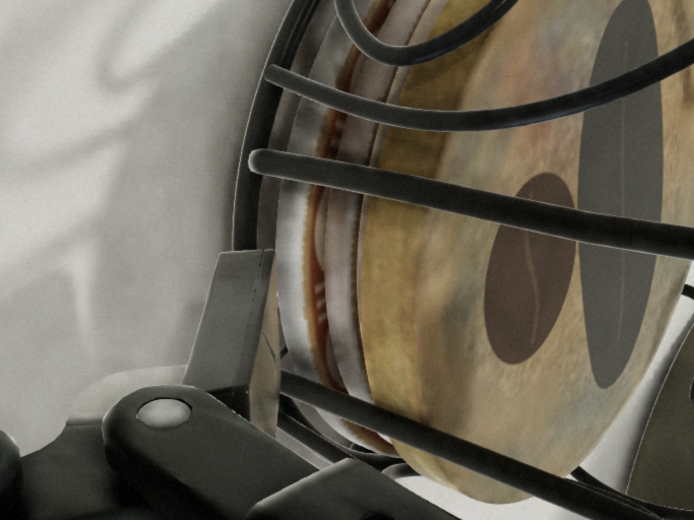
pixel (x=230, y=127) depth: 0.175m
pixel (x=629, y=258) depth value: 0.205m
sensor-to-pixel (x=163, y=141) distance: 0.165m
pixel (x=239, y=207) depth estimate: 0.169m
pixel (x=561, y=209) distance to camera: 0.137m
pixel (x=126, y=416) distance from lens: 0.111m
